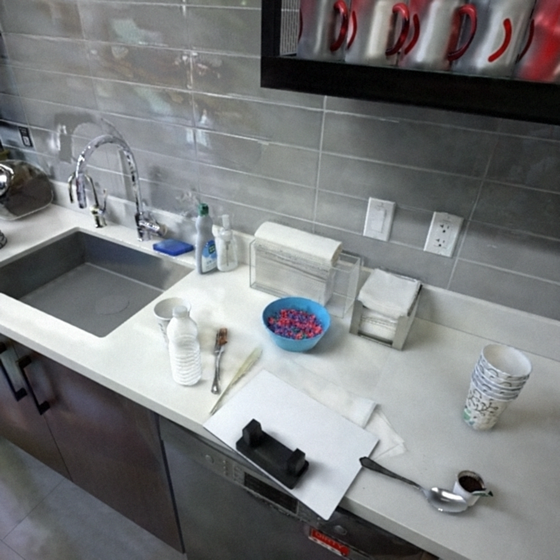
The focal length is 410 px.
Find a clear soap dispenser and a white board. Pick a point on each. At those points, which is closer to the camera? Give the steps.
Clear soap dispenser: pixel (225, 257), depth ≈ 129.8 cm
White board: pixel (336, 448), depth ≈ 80.1 cm
Depths: 80.1 < 129.8
Answer: white board
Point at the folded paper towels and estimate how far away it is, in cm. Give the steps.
Location: (281, 231)
Edges: (258, 228), (336, 250)
Size in pixels = √((336 - 258)² + (250 - 228)²) = 81 px
Actual size ≈ 23.6 cm
Depth = focal length · actual size / size in pixels = 410 · 23.6 / 81 = 119.5 cm
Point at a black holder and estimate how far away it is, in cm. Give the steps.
Location: (295, 462)
Edges: (242, 430), (303, 475)
Size in pixels = √((303 - 242)² + (475 - 430)²) = 76 px
Actual size ≈ 13.7 cm
Depth = focal length · actual size / size in pixels = 410 · 13.7 / 76 = 73.9 cm
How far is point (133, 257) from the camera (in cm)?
149.6
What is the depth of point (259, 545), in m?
1.001
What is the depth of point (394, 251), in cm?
112.2
